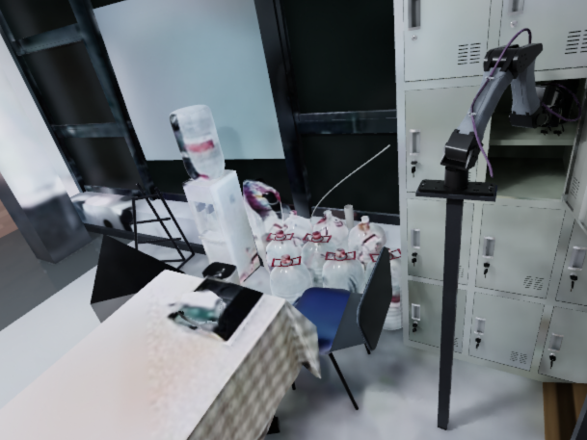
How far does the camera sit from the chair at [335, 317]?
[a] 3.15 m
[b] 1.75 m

b

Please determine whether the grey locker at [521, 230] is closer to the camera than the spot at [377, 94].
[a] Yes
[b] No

a

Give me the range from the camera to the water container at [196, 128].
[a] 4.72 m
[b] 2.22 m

b

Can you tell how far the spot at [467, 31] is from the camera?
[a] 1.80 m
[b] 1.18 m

b

